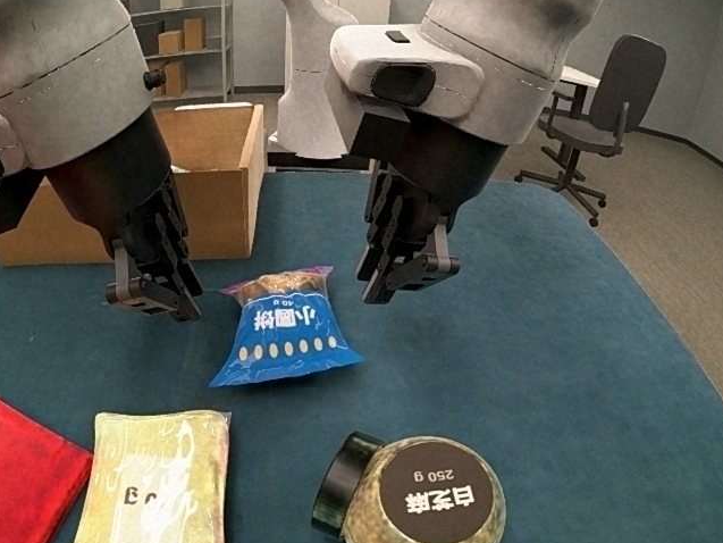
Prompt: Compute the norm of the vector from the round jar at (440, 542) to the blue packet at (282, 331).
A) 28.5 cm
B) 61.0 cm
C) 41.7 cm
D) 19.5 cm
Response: D

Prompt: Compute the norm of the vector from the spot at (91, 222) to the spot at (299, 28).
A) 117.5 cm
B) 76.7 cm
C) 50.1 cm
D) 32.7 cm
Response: C

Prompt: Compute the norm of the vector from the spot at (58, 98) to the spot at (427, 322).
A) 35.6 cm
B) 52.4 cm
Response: A

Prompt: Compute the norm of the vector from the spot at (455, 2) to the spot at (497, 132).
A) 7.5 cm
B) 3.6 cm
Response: A

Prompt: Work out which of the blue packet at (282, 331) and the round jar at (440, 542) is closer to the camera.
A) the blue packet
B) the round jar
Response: B

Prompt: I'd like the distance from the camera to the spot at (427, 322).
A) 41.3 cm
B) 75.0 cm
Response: A

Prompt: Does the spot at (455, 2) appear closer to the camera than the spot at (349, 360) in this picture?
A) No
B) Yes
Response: B

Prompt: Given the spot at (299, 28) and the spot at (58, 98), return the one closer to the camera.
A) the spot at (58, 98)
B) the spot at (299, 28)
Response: A

